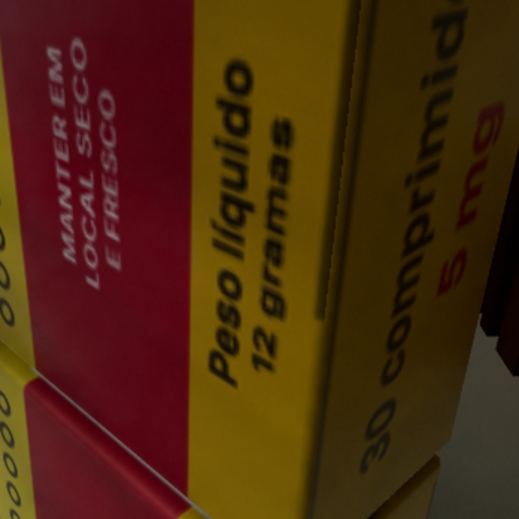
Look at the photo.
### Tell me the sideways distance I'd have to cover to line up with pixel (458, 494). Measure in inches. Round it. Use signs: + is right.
2

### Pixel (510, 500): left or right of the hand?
right

